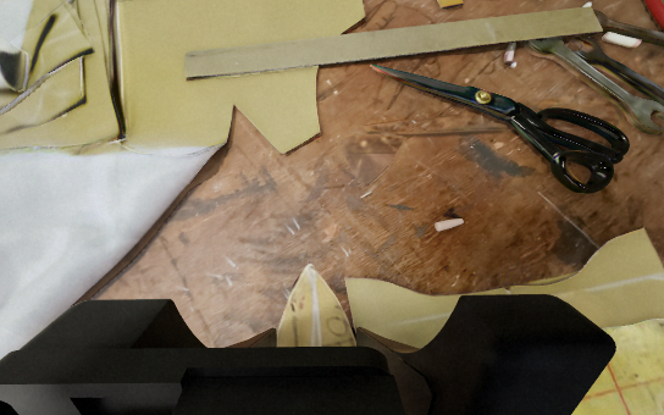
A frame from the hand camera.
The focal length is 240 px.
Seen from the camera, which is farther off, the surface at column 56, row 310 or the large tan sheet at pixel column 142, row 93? The large tan sheet at pixel column 142, row 93.
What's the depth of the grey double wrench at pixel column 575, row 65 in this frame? Approximately 30 centimeters.
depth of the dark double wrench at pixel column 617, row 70 Approximately 30 centimeters.
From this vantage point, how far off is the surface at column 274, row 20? Approximately 29 centimeters.
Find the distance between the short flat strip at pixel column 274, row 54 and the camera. Approximately 28 centimeters.
